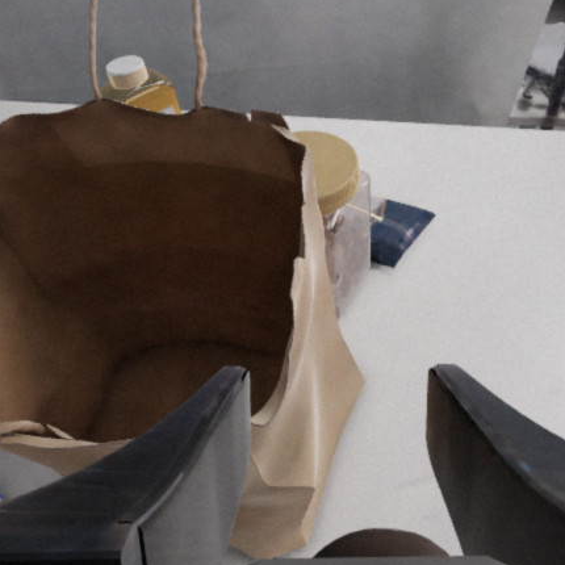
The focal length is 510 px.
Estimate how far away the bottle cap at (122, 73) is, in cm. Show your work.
Physical size ≈ 4.1 cm
Opposite edges: (109, 78), (145, 66)
Size in the image = √((145 − 109)² + (78 − 66)²) = 38 px
Distance = focal length × physical size / size in the image = 510 × 4.1 / 38 = 55.0 cm
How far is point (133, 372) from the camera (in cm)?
47.9
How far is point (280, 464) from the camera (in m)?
0.24
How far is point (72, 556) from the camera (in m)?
0.05
